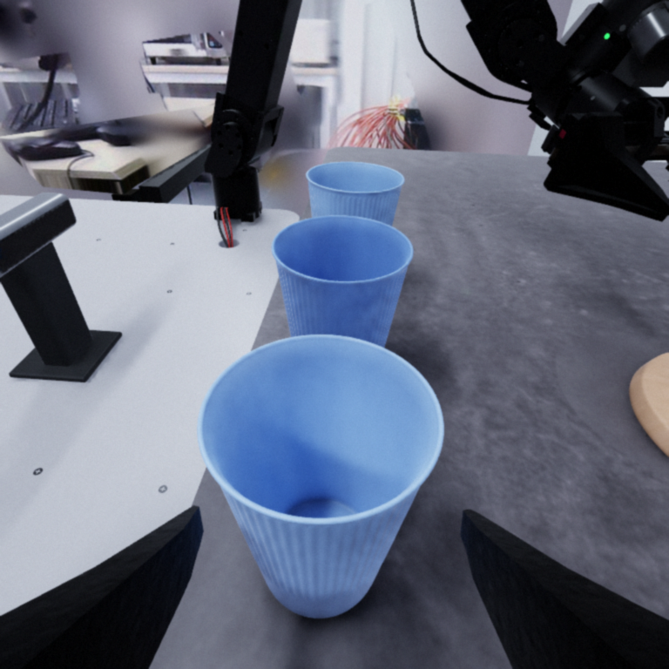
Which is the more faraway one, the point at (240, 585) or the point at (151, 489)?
The point at (151, 489)
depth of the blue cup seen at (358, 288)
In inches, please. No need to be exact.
Around 9in
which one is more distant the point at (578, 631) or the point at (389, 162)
The point at (389, 162)
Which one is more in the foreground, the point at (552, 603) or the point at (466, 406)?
The point at (552, 603)
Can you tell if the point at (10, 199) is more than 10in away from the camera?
Yes
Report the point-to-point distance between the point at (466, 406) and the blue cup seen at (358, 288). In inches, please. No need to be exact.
Around 5in
